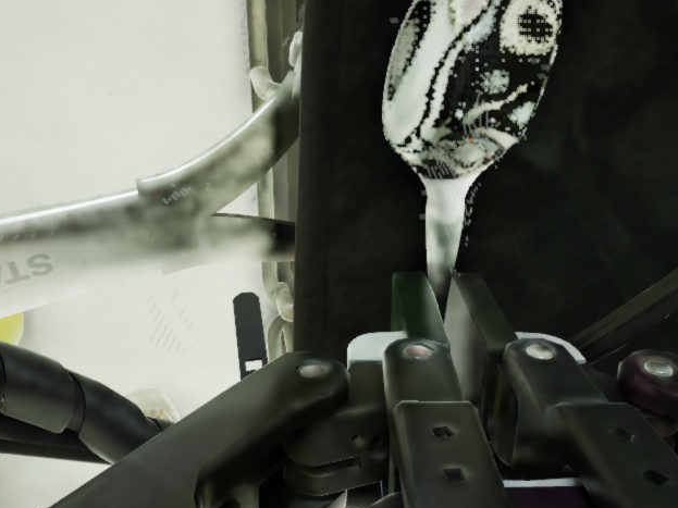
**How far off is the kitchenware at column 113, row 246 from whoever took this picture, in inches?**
6.6 inches

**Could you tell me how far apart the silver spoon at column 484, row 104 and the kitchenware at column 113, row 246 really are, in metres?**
0.089 metres

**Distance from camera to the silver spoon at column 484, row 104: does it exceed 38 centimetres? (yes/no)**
no

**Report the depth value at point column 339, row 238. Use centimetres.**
17.7 centimetres

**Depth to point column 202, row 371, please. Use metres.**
0.367 metres

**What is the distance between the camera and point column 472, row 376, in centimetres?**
14.5 centimetres

